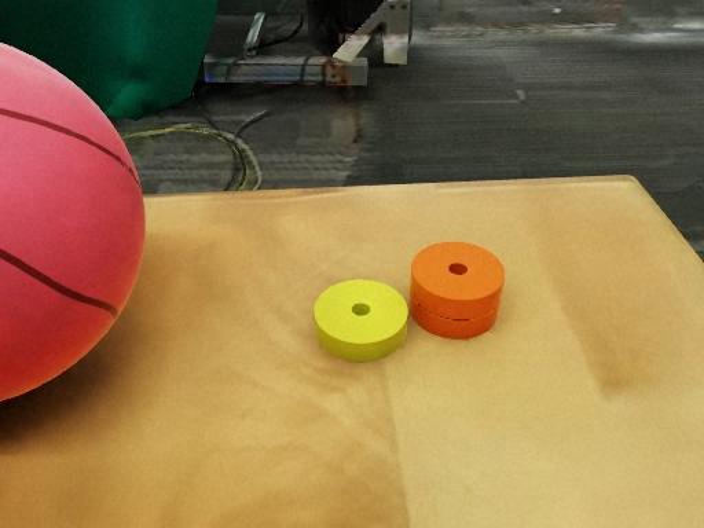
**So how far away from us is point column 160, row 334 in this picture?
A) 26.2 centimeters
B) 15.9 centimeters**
A

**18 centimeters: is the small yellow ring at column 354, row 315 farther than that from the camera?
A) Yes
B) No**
A

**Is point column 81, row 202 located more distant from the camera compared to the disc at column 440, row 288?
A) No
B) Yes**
A

